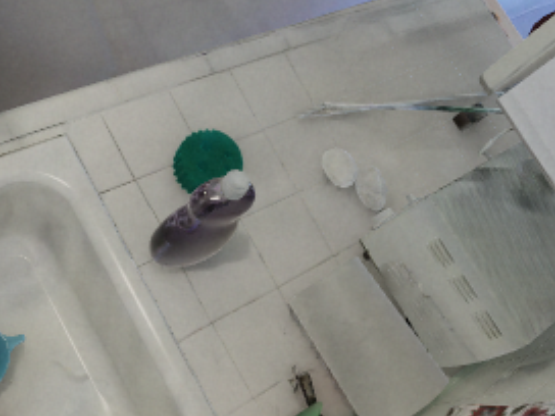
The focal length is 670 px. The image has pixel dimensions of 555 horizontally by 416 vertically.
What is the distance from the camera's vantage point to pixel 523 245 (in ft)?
2.92

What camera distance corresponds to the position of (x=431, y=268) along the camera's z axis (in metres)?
0.91

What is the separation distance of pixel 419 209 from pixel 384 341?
0.578 feet

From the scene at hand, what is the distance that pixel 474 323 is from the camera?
0.89 metres

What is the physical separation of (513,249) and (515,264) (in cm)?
1.9

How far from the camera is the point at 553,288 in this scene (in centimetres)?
88.3

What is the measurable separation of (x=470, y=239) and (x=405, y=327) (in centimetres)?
14.1

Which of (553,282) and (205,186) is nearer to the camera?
(205,186)

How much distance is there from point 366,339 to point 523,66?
0.43m

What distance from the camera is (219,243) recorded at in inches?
32.65

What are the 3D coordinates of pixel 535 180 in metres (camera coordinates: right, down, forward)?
(0.361, -0.038, 0.945)

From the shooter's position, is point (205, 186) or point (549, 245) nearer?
point (205, 186)

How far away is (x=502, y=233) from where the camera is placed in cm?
88.3

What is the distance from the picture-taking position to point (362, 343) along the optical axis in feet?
2.78

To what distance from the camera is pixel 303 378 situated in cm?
88.8

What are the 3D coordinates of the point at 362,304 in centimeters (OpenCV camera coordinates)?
(10.9, 12.4, 86.0)
